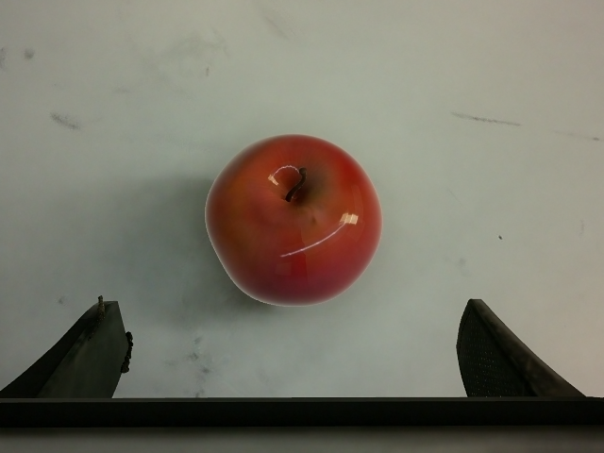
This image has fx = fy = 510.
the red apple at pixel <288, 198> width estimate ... 7 centimeters
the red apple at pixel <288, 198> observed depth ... 21 centimeters
